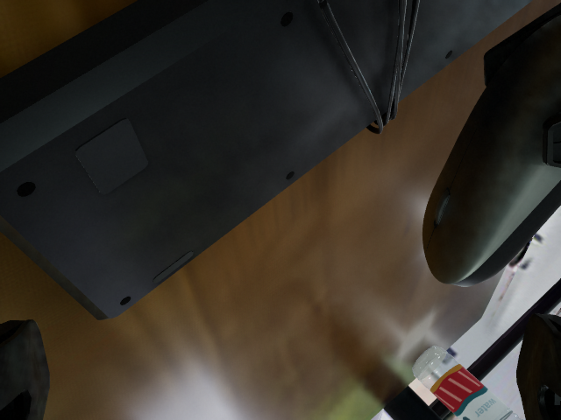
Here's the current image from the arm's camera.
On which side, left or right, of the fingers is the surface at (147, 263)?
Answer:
Left.
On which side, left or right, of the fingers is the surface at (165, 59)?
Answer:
Left.
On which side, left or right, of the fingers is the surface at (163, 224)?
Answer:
Left.
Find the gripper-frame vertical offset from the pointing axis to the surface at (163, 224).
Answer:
Down by 3.4 cm.
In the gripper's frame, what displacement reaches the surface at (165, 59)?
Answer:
Left by 3.4 cm, up by 3.5 cm, forward by 8.6 cm.
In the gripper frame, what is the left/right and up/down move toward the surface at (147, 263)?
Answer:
Left by 5.6 cm, down by 5.5 cm.
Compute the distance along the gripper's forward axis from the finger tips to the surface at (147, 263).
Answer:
12.4 cm.
